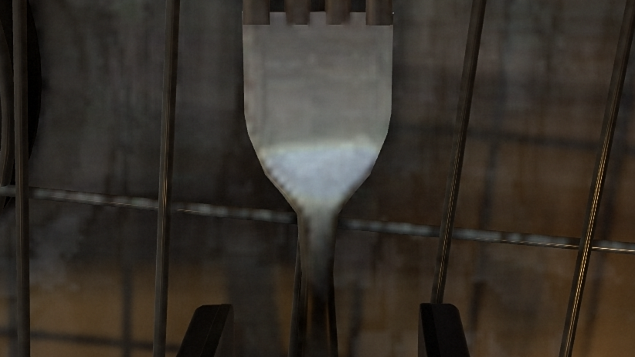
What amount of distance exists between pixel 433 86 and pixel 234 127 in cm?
4.6

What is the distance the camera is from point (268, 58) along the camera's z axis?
14.3 centimetres

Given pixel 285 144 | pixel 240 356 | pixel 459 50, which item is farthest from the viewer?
pixel 240 356

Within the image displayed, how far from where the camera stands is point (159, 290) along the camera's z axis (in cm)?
16.2

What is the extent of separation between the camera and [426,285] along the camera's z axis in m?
0.197

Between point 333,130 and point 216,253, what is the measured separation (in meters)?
0.066

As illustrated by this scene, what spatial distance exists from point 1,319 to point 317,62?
111mm

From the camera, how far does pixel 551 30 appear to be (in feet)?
0.582

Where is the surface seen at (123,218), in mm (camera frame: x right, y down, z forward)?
(-45, 9, 196)

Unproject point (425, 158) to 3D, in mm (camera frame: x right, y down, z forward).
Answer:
(24, -5, 188)

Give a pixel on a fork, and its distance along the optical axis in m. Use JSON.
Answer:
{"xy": [303, 127], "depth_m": 0.143}

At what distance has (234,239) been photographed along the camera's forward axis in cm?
19.6

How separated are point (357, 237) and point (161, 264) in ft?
0.170

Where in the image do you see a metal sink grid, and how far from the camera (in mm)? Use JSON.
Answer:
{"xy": [21, 191], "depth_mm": 156}

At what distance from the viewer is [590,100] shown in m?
0.181

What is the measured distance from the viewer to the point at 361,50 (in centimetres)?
14.2

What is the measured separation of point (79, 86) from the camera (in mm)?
187

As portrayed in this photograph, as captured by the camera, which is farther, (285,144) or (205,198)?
(205,198)

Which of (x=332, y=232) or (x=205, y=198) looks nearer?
(x=332, y=232)
